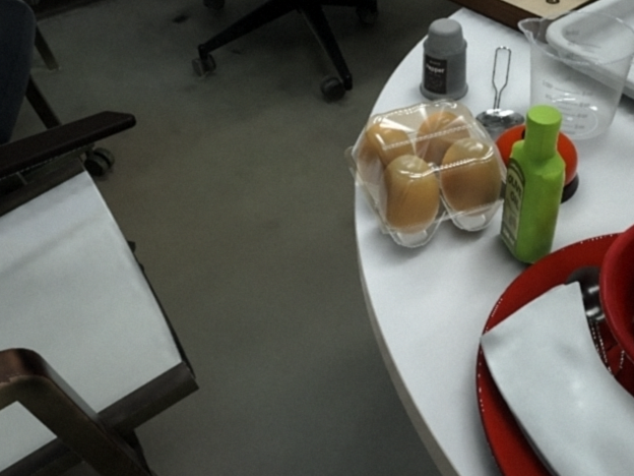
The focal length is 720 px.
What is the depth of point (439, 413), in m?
0.42
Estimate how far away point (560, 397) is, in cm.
38.4
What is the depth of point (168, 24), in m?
2.37
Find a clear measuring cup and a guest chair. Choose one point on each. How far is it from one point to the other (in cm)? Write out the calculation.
Clear measuring cup: at (566, 44), depth ≈ 62.3 cm
Guest chair: at (48, 394), depth ≈ 62.5 cm
Difference in the image plane ≈ 54.6 cm
Depth difference = 62.5 - 62.3 = 0.2 cm
Straight-line distance = sqrt(difference in the image plane^2 + depth difference^2) = sqrt(54.6^2 + 0.2^2) = 54.6 cm
